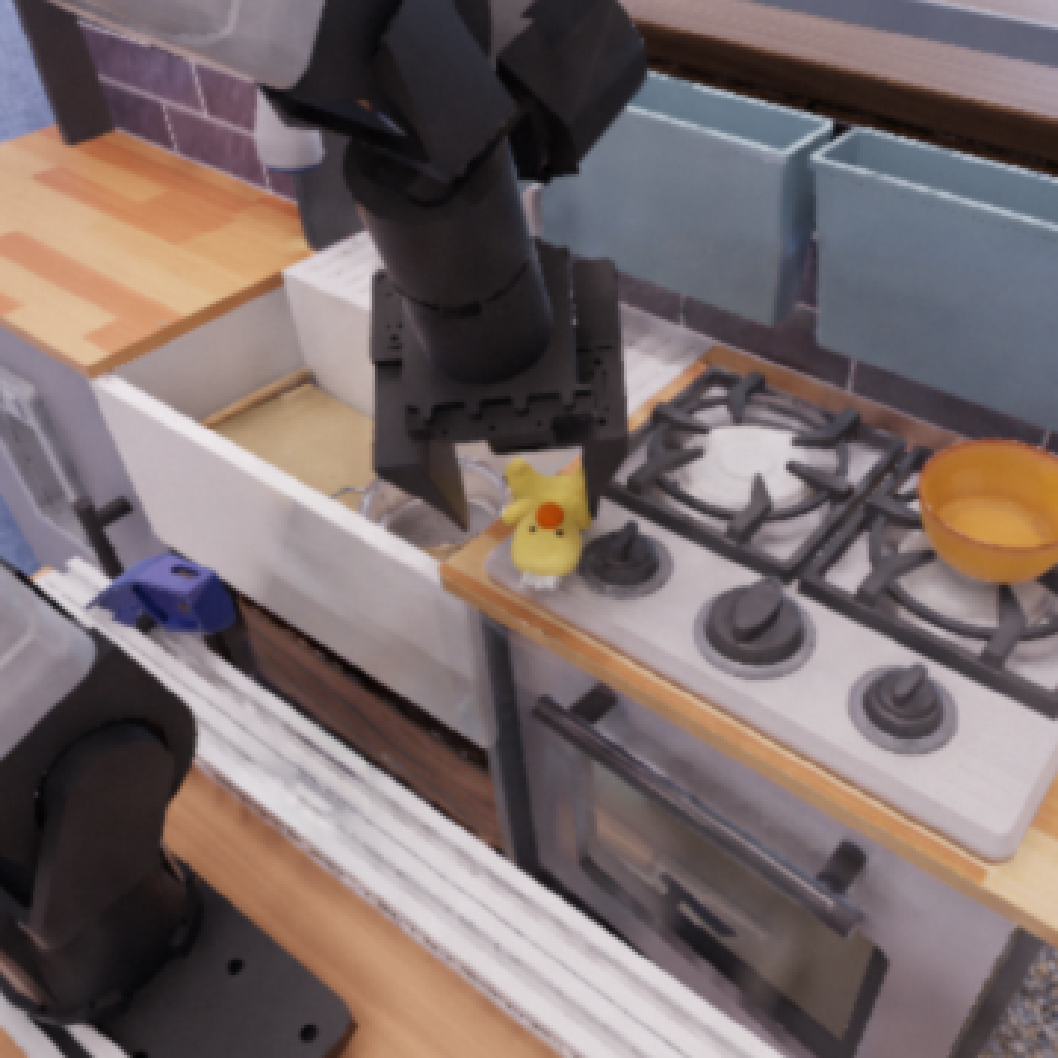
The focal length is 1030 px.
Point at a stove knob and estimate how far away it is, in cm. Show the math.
Location: (758, 607)
Opposite edges: (709, 641), (800, 610)
Size in the image = √((800 - 709)² + (641 - 610)²) = 96 px
Physical size ≈ 4.7 cm
Depth = focal length · physical size / size in the image = 1030 · 4.7 / 96 = 50.4 cm
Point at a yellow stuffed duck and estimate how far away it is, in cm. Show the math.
Location: (539, 506)
Opposite edges: (502, 522), (587, 528)
Size in the image = √((587 - 502)² + (528 - 522)²) = 85 px
Physical size ≈ 4.4 cm
Depth = focal length · physical size / size in the image = 1030 · 4.4 / 85 = 53.3 cm
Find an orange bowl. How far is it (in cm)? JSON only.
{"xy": [979, 495], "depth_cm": 54.1}
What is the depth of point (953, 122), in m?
0.660
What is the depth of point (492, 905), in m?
0.391
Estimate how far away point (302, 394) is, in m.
0.833
